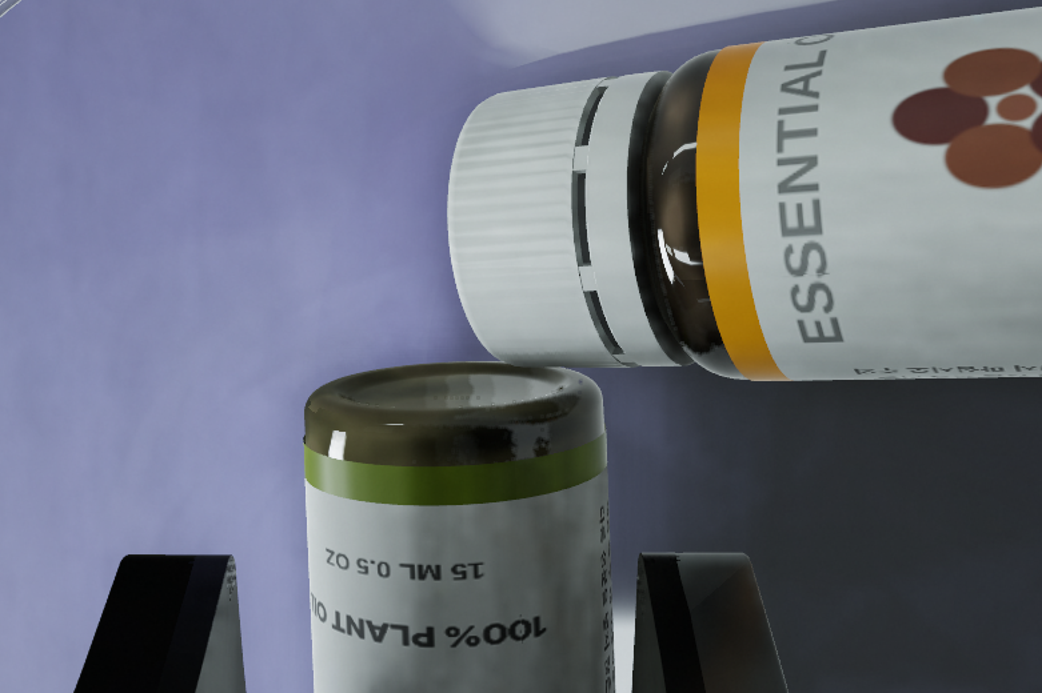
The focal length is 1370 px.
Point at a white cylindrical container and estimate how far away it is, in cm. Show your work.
Pixel: (777, 263)
Opposite edges: (899, 24), (905, 378)
Apparent span = √((905 − 899)² + (378 − 24)²) = 354 px
Real span ≈ 2.2 cm
Depth = focal length × real span ÷ apparent span = 1370 × 2.2 ÷ 354 = 8.5 cm
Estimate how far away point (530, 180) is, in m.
0.093
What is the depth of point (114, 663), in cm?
8.3
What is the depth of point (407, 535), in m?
0.097
